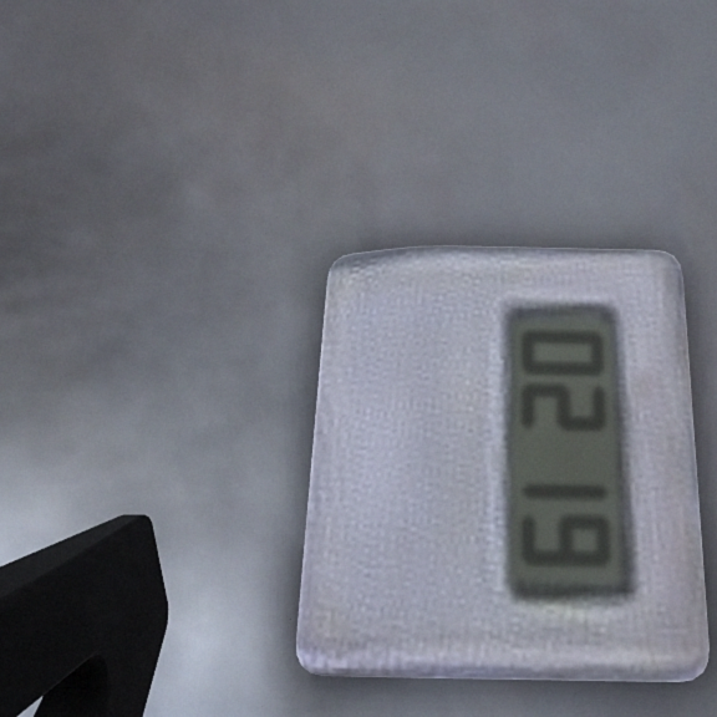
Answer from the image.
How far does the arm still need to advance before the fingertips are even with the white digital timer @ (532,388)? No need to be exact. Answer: 1 inch
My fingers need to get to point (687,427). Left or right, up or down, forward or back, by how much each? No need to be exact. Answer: 1 inch to the right; 0 inches up; 1 inch forward
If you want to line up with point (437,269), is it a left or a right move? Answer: left
